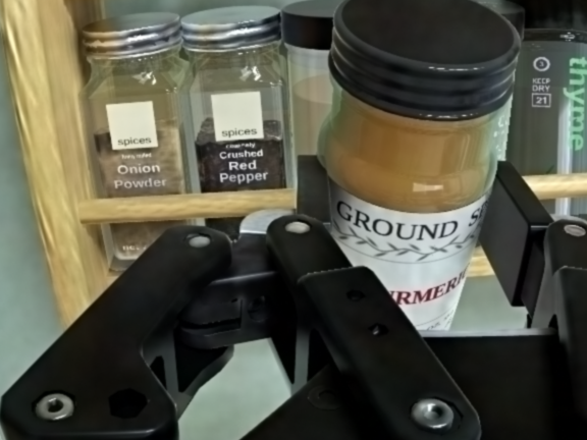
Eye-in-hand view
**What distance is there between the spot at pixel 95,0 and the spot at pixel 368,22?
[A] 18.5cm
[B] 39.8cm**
A

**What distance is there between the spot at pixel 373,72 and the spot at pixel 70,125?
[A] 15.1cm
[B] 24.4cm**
A

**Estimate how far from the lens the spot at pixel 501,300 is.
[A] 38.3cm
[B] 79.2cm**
A

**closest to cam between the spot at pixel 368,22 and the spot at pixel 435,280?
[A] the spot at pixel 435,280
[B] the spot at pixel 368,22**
B

